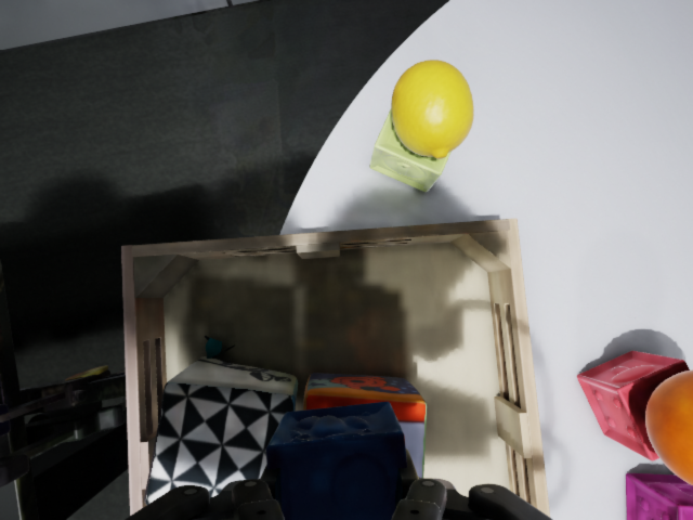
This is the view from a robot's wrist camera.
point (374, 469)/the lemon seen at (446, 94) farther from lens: The lemon seen at (446, 94).
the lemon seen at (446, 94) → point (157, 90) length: 1.089 m.
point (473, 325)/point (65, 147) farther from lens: Point (65, 147).
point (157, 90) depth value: 1.123 m.
